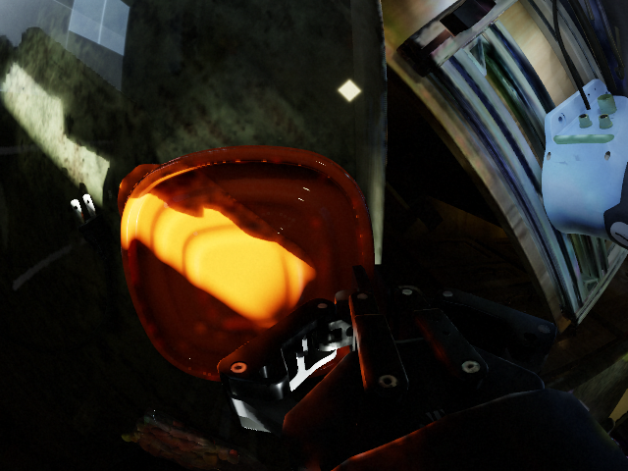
Q: Quick one: depth of point <190, 269>?
(A) 10 centimetres (B) 6 centimetres (C) 16 centimetres
A: (C)
Q: camera-to-point <400, 229> minus camera-to-point <222, 124>?
(A) 191 centimetres (B) 51 centimetres (C) 99 centimetres
A: (C)
Q: Check the photo: how much farther is point <44, 401> than point <131, 188>?
(A) 16 centimetres (B) 7 centimetres (C) 34 centimetres (D) 73 centimetres
A: (B)
Q: Less than 7 centimetres from the camera: is that where point <114, 129> is?
(A) Yes (B) No
A: (B)
Q: From where this photo was taken, how far away is point <343, 61>?
(A) 58 centimetres (B) 37 centimetres (C) 14 centimetres (D) 23 centimetres
A: (C)
